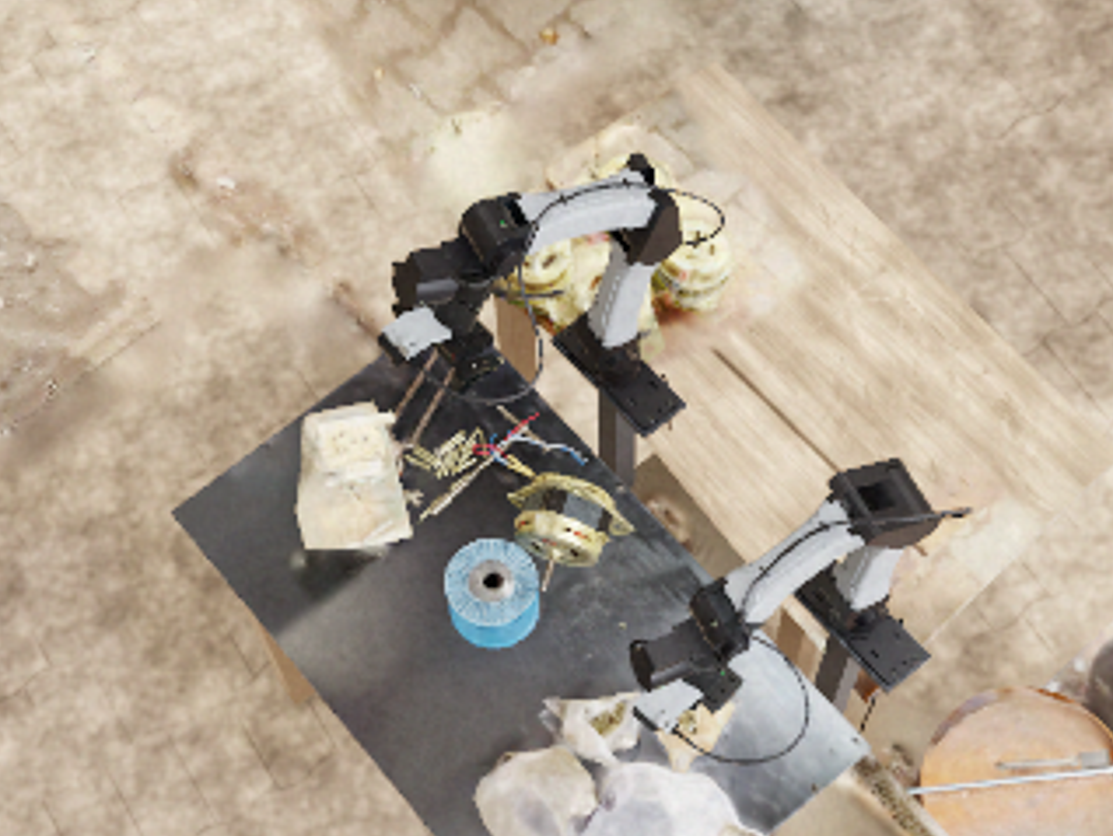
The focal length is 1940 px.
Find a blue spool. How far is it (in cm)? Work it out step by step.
Pixel: (509, 589)
Edge pixels: (491, 538), (491, 647)
Apparent size = 647 - 538 = 109 px
True size ≈ 15.4 cm
Distance = focal length · true size / apparent size = 1940 · 15.4 / 109 = 274.1 cm
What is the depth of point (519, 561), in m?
2.627
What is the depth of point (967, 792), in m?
2.888
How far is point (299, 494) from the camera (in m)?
2.727
